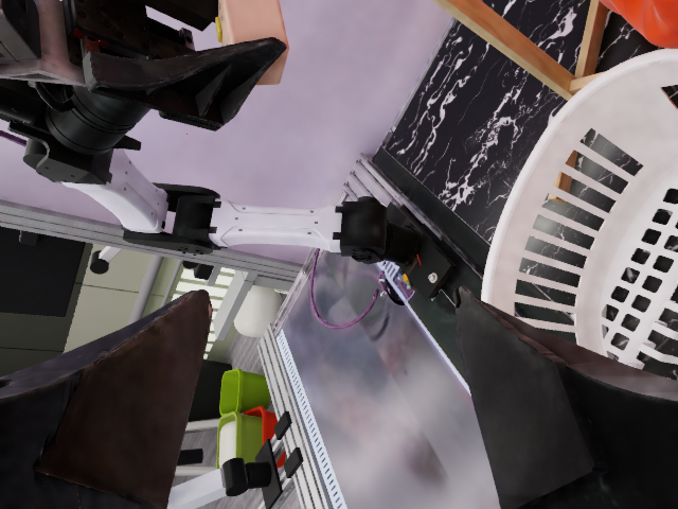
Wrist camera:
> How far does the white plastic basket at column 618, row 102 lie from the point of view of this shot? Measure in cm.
Close to 36.5 centimeters.
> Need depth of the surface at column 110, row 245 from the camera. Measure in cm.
The camera is 84.5 centimeters from the surface at column 110, row 245.
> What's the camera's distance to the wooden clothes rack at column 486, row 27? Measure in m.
0.421 meters, roughly.
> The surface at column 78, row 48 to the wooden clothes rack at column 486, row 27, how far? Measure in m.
The distance is about 0.360 meters.
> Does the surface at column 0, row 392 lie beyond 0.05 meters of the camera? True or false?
true
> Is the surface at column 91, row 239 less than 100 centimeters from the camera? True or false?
true
